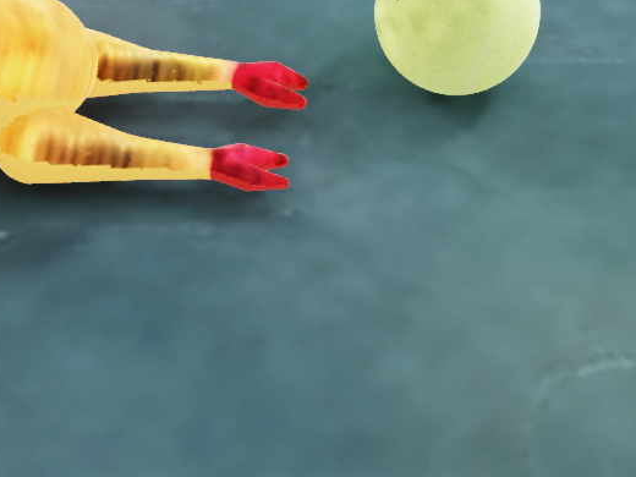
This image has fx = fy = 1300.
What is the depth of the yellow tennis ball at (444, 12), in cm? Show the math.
True span ≈ 6.5 cm
Edge pixels: (374, 12), (540, 12)
Span in the image = 540 − 374 = 166 px
Depth = focal length × true span ÷ span in the image = 1300 × 6.5 ÷ 166 = 50.9 cm
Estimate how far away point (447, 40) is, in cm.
49.9
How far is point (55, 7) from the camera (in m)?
0.476
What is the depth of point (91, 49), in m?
0.485
